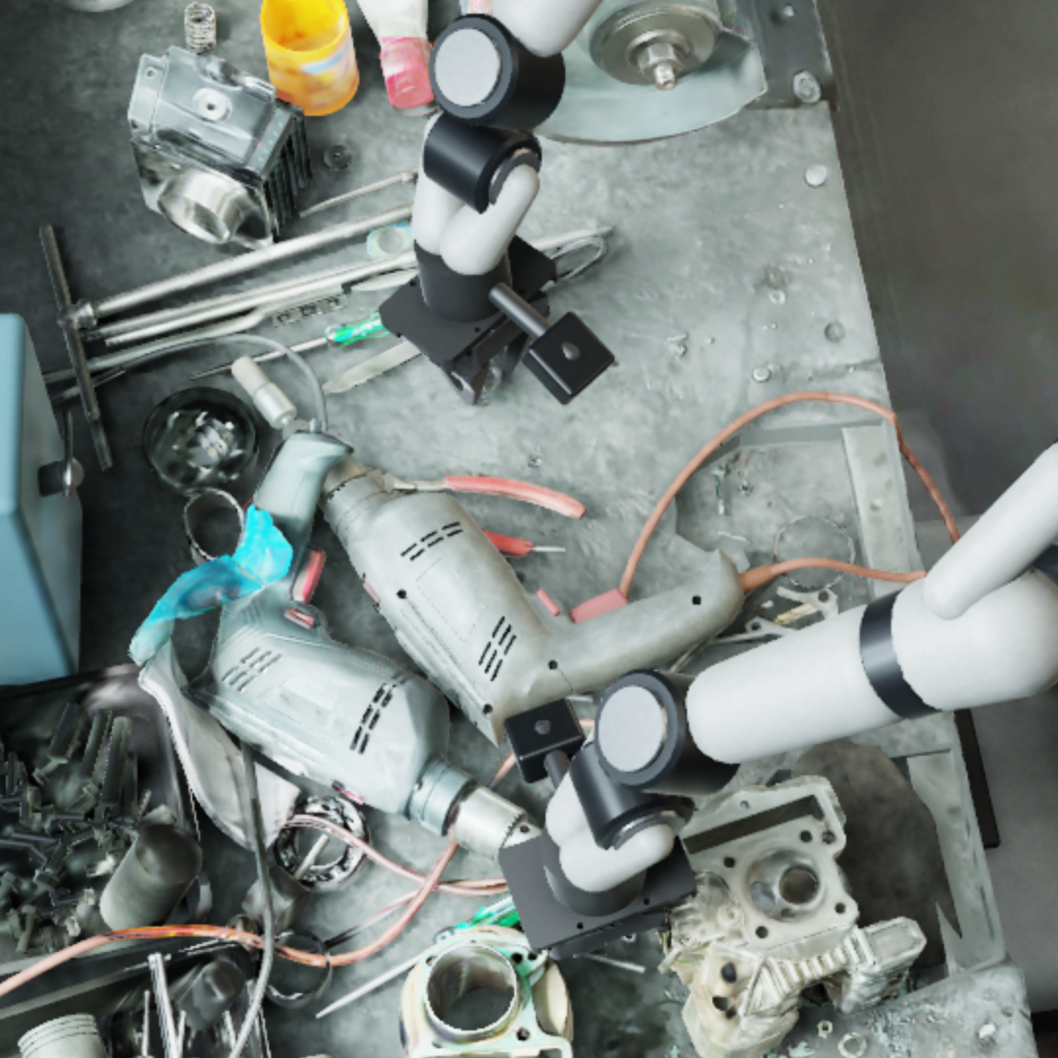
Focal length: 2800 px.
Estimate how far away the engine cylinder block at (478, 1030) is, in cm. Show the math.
True span ≈ 10.2 cm
Endpoints: (400, 1036), (573, 1024)
Apparent span = √((573 - 400)² + (1036 - 1024)²) = 173 px
Depth = focal length · true span / apparent span = 2800 · 10.2 / 173 = 165.1 cm
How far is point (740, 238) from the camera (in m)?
1.933
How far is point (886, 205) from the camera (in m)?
2.962
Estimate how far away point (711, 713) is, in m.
1.427
